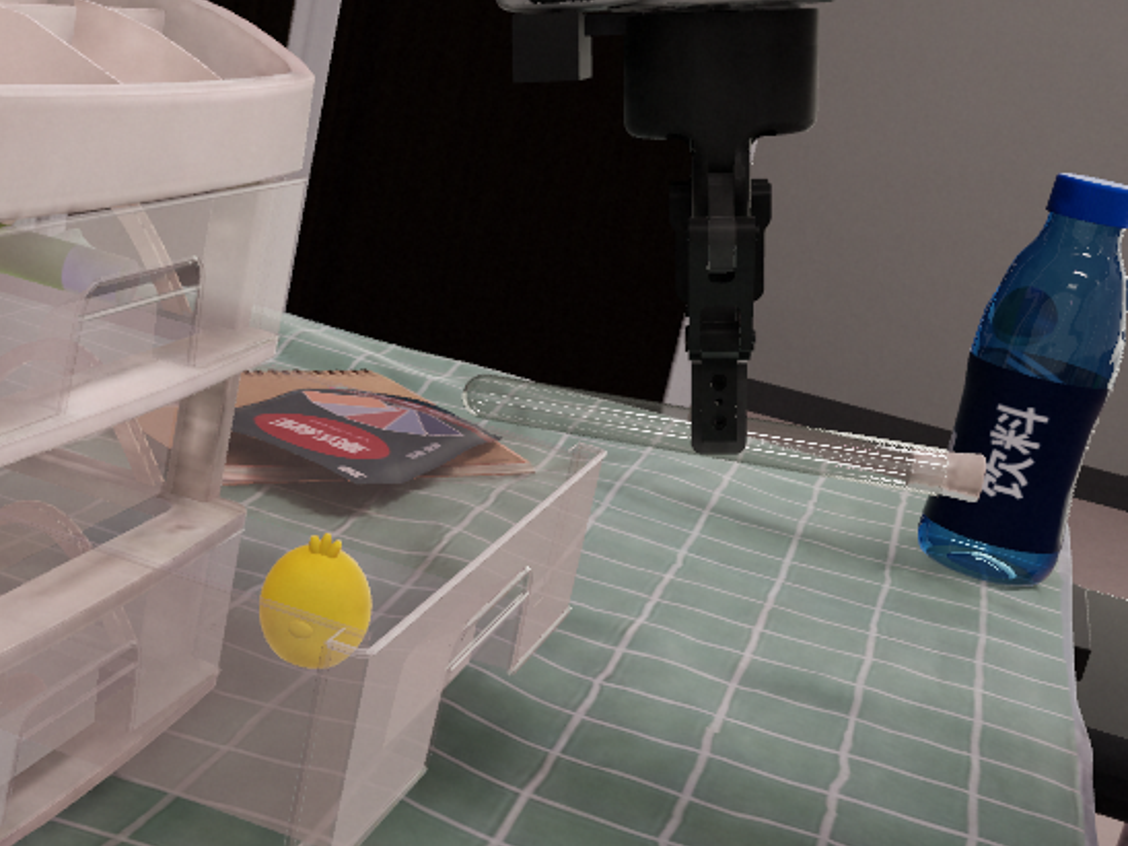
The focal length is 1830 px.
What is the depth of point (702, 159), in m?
0.694
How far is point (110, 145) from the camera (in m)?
0.462
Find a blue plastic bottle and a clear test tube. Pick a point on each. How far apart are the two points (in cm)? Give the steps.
Blue plastic bottle: at (1013, 532), depth ~ 93.6 cm
Clear test tube: at (645, 420), depth ~ 75.0 cm
Difference across the image ~ 22.5 cm
Depth difference = 93.6 - 75.0 = 18.6 cm
Distance = sqrt(difference across the image**2 + depth difference**2) = sqrt(22.5**2 + 18.6**2) = 29.2 cm
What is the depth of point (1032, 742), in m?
0.749
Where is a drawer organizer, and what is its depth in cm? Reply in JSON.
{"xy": [56, 441], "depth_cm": 47.9}
